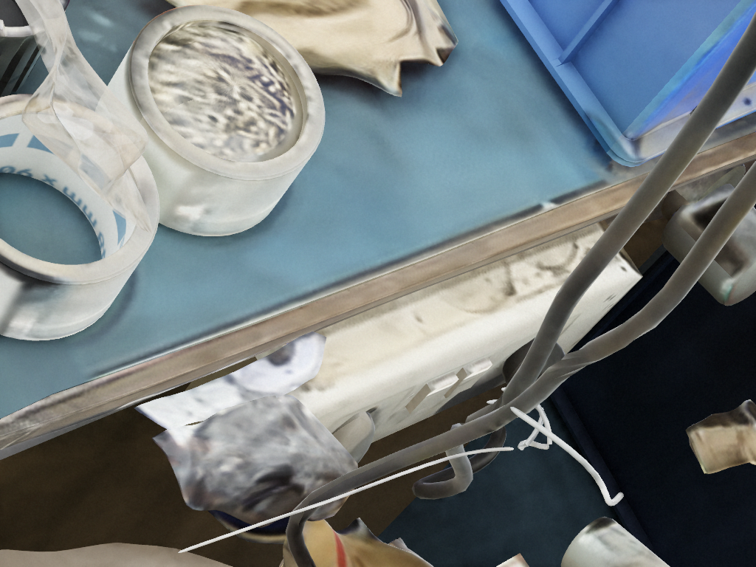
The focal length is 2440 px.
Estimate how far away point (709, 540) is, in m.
1.93
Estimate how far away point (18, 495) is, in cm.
123.1
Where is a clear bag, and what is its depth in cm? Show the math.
Position in the image: (74, 128)
Edge pixels: (42, 144), (115, 96)
Apparent size = sqrt((115 - 42)**2 + (144 - 96)**2) = 87 px
True size ~ 3.4 cm
Distance from the camera = focal length * true size / apparent size = 2440 * 3.4 / 87 = 95.4 cm
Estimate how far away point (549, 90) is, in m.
1.19
